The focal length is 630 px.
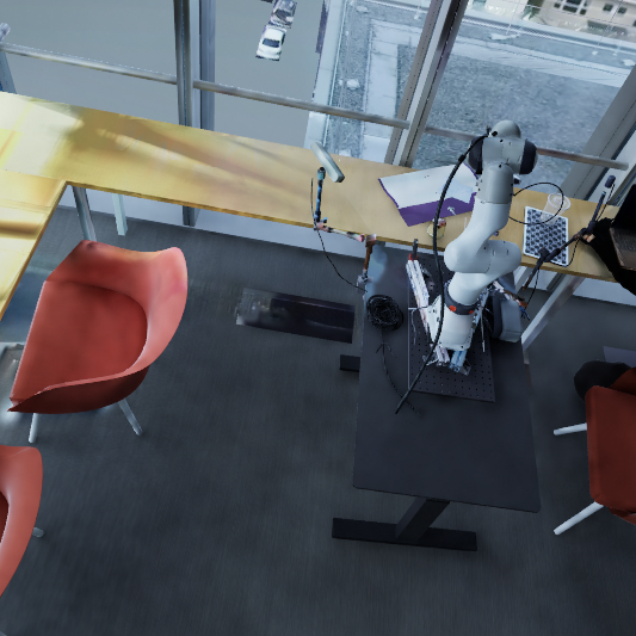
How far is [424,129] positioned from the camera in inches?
106.57

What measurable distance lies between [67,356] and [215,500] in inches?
32.45

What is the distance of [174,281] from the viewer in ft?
7.384

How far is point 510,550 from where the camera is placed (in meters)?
2.649

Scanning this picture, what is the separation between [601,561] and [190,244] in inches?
96.42

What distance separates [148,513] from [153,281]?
36.39 inches

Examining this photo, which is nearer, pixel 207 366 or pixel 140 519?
pixel 140 519

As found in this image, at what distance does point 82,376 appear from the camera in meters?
2.328

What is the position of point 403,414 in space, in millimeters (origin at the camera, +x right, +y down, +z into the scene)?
(287, 322, 2107)

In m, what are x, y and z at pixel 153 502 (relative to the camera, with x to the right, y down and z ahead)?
(-0.658, 0.738, 2.558)

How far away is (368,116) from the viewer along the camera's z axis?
272.1 cm

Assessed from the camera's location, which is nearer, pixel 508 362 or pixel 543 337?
pixel 508 362

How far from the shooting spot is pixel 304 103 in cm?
270.6

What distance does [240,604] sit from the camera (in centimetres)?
239.4

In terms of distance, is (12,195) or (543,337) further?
(543,337)

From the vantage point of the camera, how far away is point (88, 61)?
2.654 m

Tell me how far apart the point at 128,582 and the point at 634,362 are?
8.723 feet
